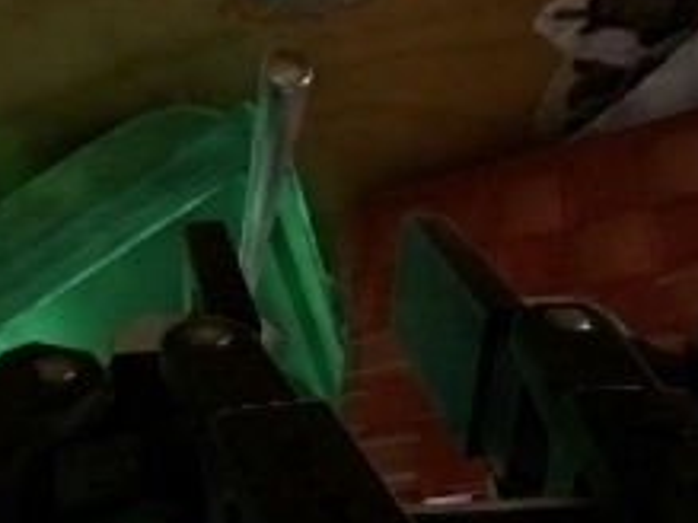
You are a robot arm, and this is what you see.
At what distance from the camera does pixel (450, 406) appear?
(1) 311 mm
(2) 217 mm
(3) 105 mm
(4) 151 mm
4
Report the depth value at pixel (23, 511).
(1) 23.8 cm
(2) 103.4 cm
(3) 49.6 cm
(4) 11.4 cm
4
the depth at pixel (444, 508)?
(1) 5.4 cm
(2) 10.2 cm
2
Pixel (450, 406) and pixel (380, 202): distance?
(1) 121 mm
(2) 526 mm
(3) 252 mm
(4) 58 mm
1
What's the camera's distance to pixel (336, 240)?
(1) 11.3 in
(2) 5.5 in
1
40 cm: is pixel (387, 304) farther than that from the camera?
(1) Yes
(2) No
2
